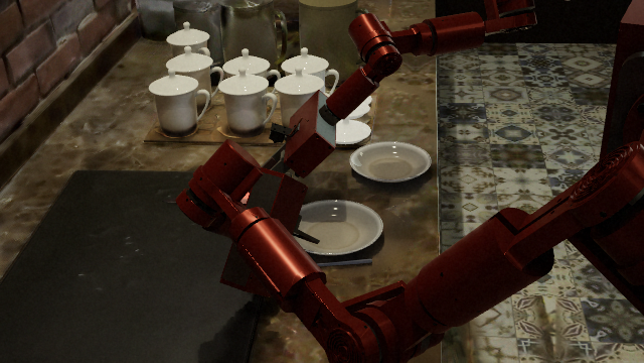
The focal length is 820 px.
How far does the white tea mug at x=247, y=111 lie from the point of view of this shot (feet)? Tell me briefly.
I'd estimate 5 feet.
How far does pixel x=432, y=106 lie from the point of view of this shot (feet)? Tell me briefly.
I'd estimate 6 feet.
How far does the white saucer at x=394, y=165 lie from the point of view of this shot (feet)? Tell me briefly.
I'd estimate 5 feet.
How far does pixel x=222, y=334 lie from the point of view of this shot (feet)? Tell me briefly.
I'd estimate 4 feet.
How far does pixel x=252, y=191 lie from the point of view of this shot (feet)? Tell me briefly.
I'd estimate 4 feet.
